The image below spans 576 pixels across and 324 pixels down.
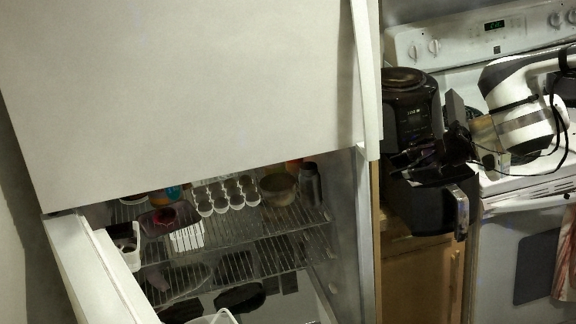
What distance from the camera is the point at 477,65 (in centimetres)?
228.6

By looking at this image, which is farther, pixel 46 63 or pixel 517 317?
pixel 517 317

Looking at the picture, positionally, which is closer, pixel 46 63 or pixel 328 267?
pixel 46 63

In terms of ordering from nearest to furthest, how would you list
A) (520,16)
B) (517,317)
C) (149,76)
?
1. (149,76)
2. (517,317)
3. (520,16)

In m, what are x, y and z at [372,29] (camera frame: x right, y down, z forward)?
(0.176, -0.277, 1.336)

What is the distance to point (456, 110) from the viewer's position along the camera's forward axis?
4.014 ft

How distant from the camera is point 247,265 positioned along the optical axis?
2.31 m

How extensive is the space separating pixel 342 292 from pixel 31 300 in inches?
38.14

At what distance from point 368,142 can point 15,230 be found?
77.7 cm

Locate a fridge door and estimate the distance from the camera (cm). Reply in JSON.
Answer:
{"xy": [108, 274], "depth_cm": 117.9}

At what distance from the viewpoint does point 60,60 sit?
1.20 m

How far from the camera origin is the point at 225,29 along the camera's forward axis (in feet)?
4.12

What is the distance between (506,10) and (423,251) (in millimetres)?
922

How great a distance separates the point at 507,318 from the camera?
2.07 m

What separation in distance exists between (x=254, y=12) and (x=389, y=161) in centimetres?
63.3

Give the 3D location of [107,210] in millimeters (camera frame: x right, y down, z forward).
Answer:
(-580, 156, 2052)

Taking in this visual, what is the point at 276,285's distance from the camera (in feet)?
7.36

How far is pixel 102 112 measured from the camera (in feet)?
4.16
